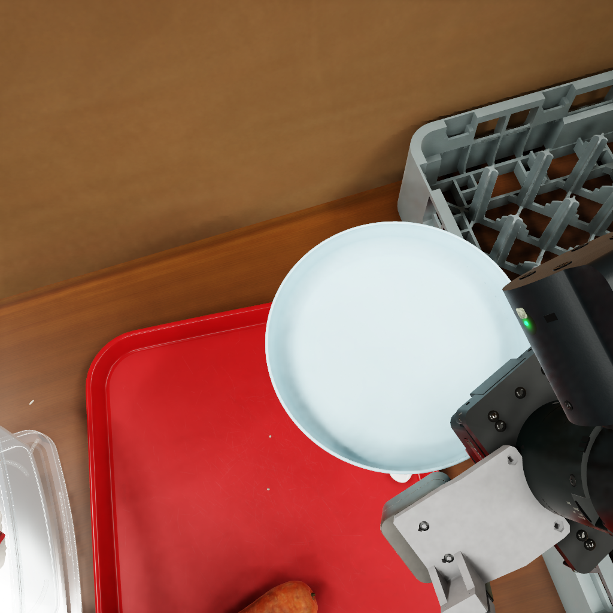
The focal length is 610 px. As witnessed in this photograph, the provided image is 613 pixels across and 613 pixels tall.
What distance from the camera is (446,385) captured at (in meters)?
0.433

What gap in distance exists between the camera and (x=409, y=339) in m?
0.448

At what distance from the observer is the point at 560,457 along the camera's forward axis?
0.892ft

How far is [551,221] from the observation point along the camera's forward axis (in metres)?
0.567

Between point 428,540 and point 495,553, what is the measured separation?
0.107 feet

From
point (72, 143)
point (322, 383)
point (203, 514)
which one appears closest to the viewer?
point (322, 383)

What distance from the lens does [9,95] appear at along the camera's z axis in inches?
16.50

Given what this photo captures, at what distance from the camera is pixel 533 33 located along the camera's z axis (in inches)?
20.32

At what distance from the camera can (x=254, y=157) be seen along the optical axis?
0.555 m

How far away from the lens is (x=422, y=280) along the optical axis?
0.464 meters

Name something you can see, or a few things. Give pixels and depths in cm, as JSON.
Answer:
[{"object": "gray dishwasher rack", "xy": [439, 155], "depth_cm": 59.8}]

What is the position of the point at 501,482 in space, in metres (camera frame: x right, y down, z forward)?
(0.095, 0.086, 0.301)

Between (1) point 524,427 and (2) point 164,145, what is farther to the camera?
(2) point 164,145

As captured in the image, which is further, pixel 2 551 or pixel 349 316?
pixel 2 551

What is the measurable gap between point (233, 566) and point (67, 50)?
41.7 centimetres

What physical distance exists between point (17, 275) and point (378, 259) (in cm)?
37.1

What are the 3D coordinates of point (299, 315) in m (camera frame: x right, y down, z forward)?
(-0.006, 0.007, 0.459)

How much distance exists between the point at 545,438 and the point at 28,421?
485 mm
